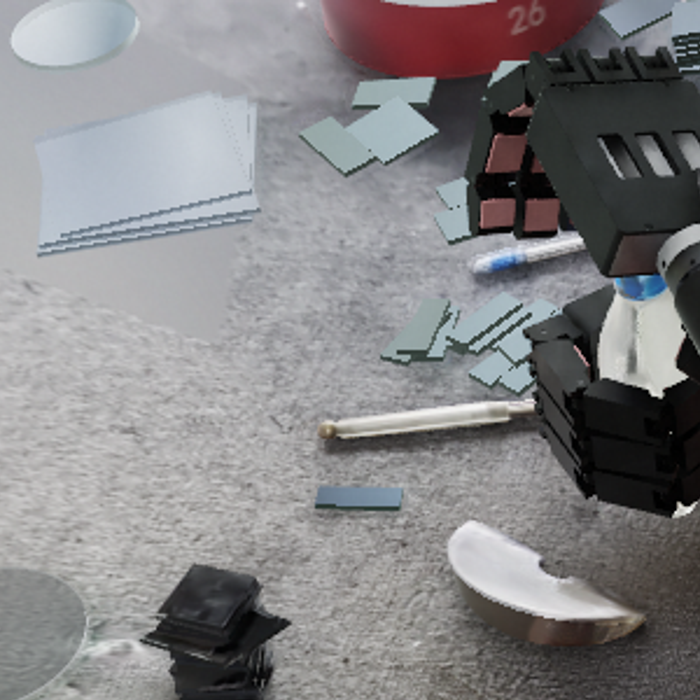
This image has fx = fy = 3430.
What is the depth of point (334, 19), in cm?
291.1
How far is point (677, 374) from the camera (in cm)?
225.0
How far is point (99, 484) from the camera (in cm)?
253.9
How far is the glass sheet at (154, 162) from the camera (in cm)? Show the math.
True span ≈ 15.4 cm
Endpoints: (49, 192), (230, 142)
Span in the image = √((230 − 49)² + (192 − 142)²) = 188 px
Depth = focal length × true span ÷ span in the image = 3430 × 15.4 ÷ 188 = 281.0 cm
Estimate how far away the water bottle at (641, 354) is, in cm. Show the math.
True span ≈ 5.8 cm
Endpoints: (639, 301), (643, 386)
Span in the image = √((643 − 639)² + (386 − 301)²) = 85 px
Depth = focal length × true span ÷ span in the image = 3430 × 5.8 ÷ 85 = 234.0 cm
